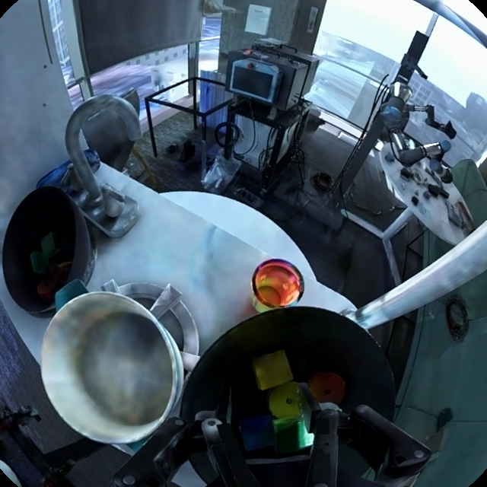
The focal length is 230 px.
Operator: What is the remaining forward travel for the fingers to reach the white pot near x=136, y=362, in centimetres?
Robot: 3.7
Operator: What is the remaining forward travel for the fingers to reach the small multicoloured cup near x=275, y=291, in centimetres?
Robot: 11.7
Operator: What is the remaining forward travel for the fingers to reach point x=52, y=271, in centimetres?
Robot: 9.5
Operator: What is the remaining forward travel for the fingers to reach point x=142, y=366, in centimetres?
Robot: 3.7
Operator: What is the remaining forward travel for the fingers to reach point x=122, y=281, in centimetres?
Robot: 10.2
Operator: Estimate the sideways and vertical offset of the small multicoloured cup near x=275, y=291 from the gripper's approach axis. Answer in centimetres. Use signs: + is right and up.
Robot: [2.2, 6.2]
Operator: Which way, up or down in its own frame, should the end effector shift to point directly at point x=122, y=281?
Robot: up
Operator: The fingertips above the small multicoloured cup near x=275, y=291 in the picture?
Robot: Nope.
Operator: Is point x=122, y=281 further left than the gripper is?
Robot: Yep.
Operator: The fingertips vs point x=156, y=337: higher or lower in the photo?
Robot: Lower.
